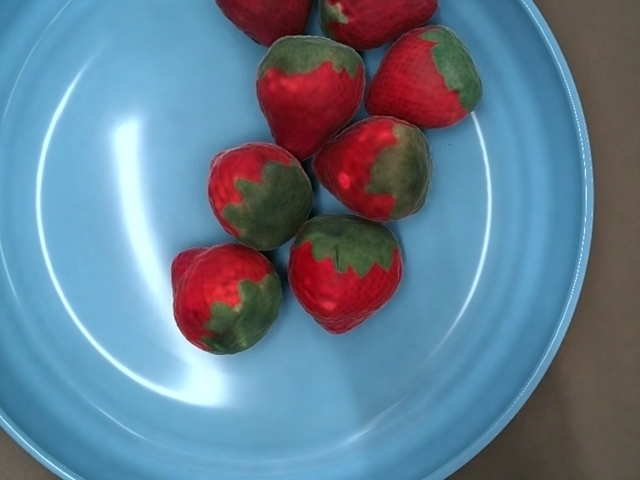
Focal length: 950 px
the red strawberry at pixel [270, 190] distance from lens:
27 centimeters
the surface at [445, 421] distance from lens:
29 centimeters
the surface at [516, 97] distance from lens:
30 centimeters
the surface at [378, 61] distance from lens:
30 centimeters
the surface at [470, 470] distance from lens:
31 centimeters
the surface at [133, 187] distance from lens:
30 centimeters
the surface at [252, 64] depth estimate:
30 centimeters
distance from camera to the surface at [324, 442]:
30 centimeters
